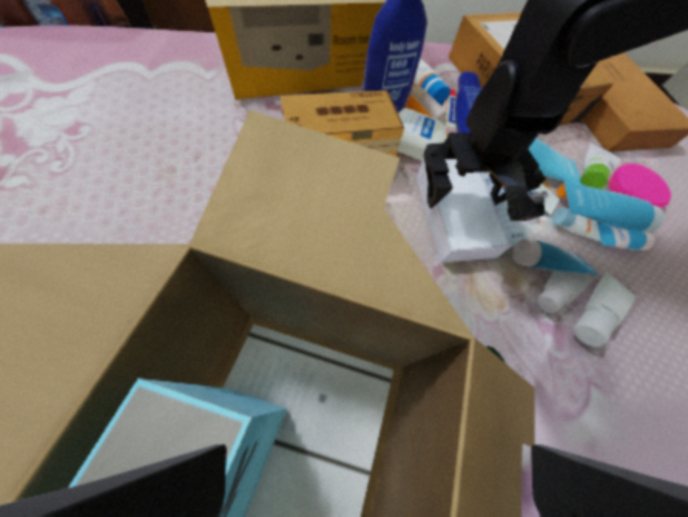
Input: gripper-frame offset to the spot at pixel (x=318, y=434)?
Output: 54 mm left, then 111 mm down, then 215 mm forward
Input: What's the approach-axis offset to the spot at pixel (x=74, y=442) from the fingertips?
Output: approximately 76 mm
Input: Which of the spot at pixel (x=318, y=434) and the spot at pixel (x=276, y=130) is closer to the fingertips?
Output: the spot at pixel (x=276, y=130)
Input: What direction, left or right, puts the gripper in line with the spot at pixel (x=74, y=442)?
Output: left
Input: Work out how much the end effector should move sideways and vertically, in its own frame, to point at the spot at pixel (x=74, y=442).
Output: 153 mm left, then 37 mm down
